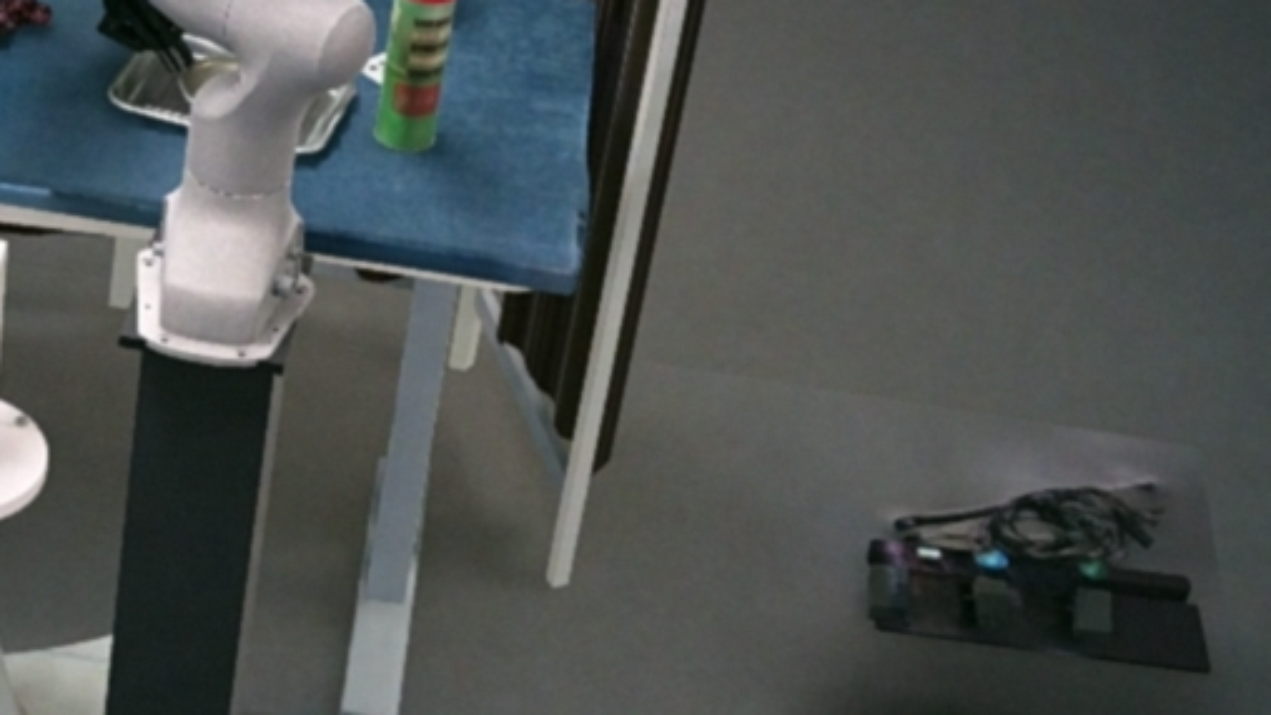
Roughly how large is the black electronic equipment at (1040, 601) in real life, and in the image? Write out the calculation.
Physical span ≈ 45.2 cm
Opposite edges: (867, 579), (1200, 623)
Apparent span = sqrt((1200 - 867)^2 + (623 - 579)^2) = 336 px
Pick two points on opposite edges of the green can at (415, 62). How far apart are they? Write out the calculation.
Physical span ≈ 6.6 cm
Opposite edges: (386, 58), (445, 67)
Apparent span = sqrt((445 - 386)^2 + (67 - 58)^2) = 60 px
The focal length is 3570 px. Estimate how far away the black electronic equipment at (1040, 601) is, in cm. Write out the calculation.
Depth = focal length * physical span / apparent span = 3570 * 45.2 / 336 = 480.2 cm
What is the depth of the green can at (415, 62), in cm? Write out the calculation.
Depth = focal length * physical span / apparent span = 3570 * 6.6 / 60 = 392.7 cm
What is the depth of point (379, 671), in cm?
436.8
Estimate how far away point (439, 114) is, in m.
4.063
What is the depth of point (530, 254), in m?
3.857
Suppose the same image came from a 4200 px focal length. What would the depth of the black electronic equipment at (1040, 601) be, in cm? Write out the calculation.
Depth = focal length * physical span / apparent span = 4200 * 45.2 / 336 = 565.0 cm
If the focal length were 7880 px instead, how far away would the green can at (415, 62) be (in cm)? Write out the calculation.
Depth = focal length * physical span / apparent span = 7880 * 6.6 / 60 = 866.8 cm
